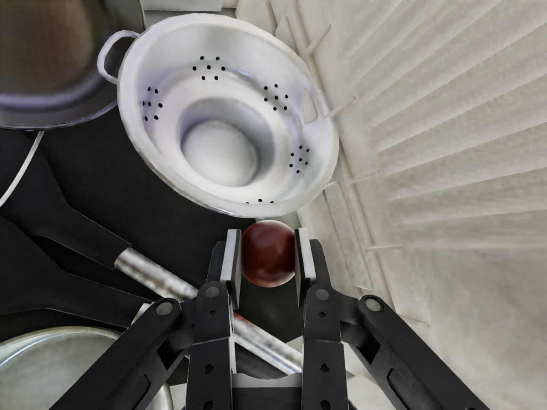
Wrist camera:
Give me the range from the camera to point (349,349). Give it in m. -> about 0.17 m
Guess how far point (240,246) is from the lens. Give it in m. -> about 0.14 m
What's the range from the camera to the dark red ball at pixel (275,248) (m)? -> about 0.13 m
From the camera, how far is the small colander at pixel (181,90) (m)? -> about 0.14 m
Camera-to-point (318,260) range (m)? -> about 0.12 m
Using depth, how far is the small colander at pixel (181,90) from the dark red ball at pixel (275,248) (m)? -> about 0.10 m
